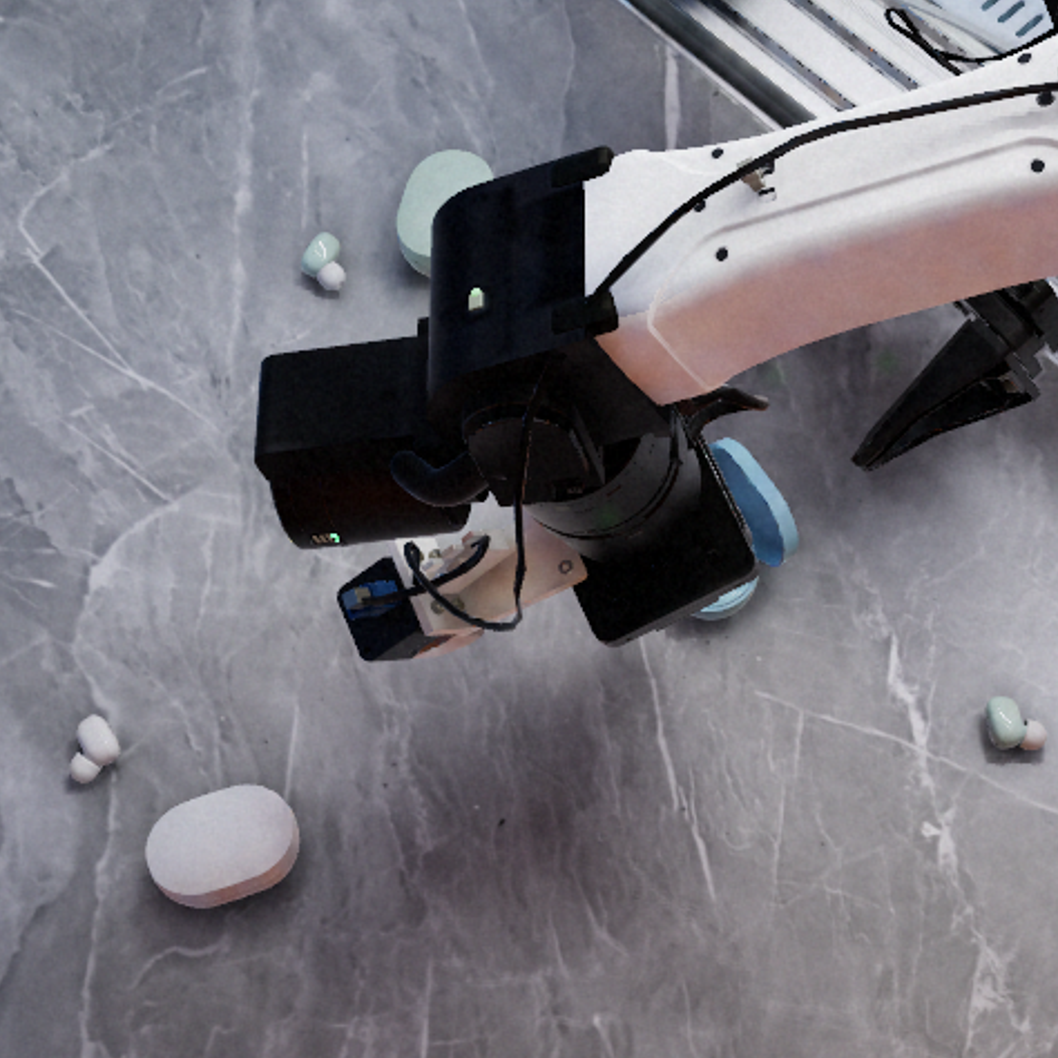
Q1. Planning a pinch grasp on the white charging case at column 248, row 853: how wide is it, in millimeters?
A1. 60mm.

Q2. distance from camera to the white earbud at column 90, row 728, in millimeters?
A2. 981mm.

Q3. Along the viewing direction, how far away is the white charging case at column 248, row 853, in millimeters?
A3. 939mm.

